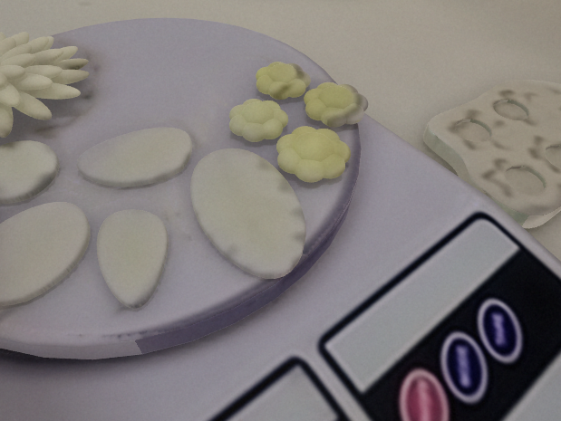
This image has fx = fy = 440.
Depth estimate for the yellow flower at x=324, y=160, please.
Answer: 4.9 inches
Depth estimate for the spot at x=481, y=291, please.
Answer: 4.7 inches
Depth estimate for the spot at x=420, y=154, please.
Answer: 5.9 inches
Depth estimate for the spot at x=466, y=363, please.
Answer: 4.3 inches
